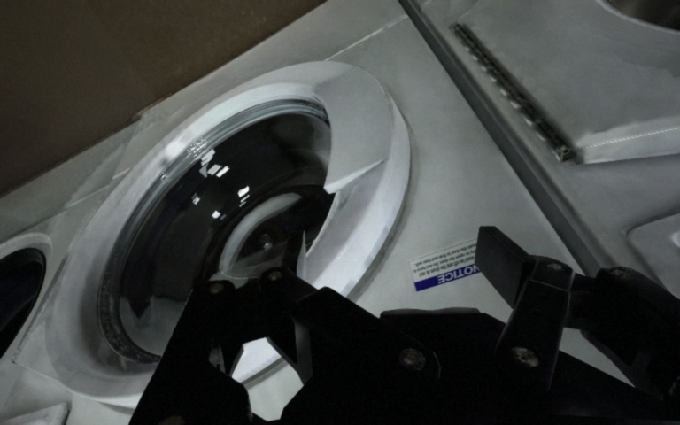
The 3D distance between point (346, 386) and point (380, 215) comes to 21.7 centimeters.
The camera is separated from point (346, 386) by 7.3 centimeters.
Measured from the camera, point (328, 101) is 38.4 centimeters away.
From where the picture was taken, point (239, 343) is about 11.0 centimeters away.
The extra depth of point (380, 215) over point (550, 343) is 20.9 centimeters.
